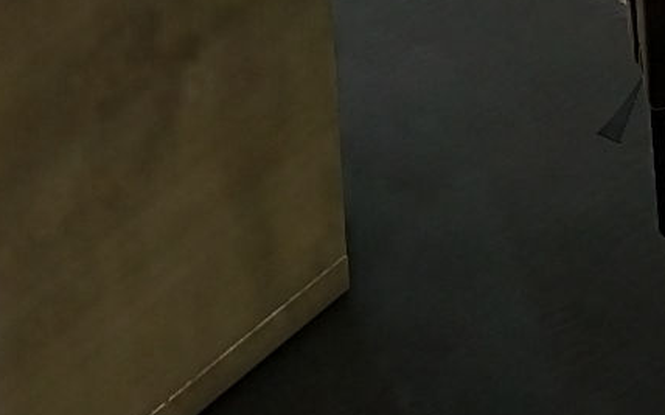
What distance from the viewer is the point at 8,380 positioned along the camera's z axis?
53.9cm

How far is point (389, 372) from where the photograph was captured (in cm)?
60.8

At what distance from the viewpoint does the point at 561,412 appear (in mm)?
592

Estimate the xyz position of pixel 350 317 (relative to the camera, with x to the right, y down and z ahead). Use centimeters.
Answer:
(0.4, 2.2, 62.7)

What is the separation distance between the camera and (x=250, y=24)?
581mm

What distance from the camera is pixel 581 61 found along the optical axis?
72.5 centimetres

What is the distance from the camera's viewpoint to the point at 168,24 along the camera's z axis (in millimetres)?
558

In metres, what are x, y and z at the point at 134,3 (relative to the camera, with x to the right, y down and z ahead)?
(-0.034, -0.035, 0.548)

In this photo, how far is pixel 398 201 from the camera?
26.35 inches

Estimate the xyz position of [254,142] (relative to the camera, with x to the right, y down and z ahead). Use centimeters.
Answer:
(-1.5, -1.2, 59.1)

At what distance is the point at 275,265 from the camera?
608mm

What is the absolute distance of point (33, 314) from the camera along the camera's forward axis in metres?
0.54
